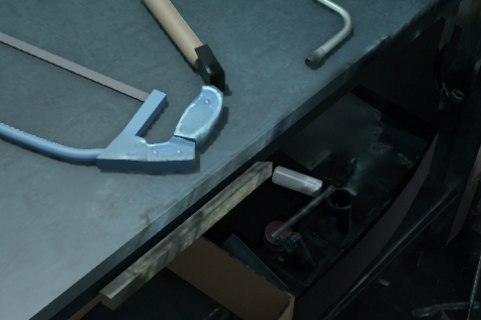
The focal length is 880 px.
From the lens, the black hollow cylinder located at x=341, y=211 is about 1.4 metres away.
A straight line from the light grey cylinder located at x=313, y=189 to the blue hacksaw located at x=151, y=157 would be 0.6 metres long.
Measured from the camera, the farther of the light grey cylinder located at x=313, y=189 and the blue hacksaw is the light grey cylinder.
